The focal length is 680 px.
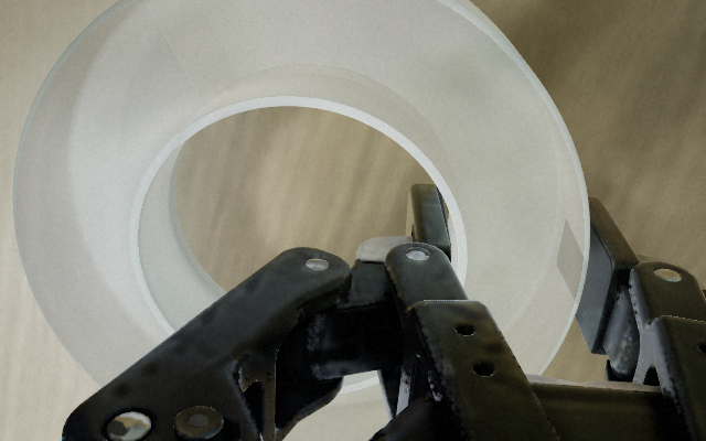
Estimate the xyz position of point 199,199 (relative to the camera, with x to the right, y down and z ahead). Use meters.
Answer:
(-0.045, -0.006, 0.198)

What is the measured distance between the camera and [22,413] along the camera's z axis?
239mm

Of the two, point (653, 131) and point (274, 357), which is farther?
point (653, 131)

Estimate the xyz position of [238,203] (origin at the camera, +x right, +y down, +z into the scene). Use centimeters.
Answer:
(-3.3, -0.5, 19.7)

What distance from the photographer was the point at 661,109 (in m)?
0.176

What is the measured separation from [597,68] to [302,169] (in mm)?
82

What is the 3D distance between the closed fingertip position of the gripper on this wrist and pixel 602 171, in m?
0.036

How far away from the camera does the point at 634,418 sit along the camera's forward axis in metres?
0.092

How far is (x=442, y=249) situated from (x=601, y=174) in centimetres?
7.3

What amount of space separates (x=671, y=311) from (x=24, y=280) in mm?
186

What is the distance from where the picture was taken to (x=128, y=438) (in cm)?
8.1

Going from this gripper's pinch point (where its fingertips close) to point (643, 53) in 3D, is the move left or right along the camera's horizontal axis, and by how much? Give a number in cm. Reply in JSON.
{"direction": "right", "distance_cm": 3.6}

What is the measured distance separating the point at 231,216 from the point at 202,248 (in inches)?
0.57

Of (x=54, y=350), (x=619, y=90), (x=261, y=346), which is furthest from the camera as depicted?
(x=54, y=350)

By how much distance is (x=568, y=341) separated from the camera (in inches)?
8.22

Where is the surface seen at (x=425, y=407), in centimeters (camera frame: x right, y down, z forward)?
(1.0, 2.5, 9.2)

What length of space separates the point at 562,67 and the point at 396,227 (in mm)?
62

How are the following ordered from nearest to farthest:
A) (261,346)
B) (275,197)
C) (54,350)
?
(261,346) < (275,197) < (54,350)

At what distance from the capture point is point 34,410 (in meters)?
0.238

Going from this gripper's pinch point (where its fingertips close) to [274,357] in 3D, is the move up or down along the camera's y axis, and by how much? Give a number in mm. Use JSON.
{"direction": "down", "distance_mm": 21}

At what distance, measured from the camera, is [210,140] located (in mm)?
189

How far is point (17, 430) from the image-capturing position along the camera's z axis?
24.3 centimetres

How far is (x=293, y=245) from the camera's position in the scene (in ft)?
0.662

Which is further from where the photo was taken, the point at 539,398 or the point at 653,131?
the point at 653,131

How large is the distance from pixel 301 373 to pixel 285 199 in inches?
3.10

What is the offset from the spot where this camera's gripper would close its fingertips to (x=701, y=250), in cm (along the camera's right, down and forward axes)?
(6.1, 0.8, 2.0)

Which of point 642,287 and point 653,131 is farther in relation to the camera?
point 653,131
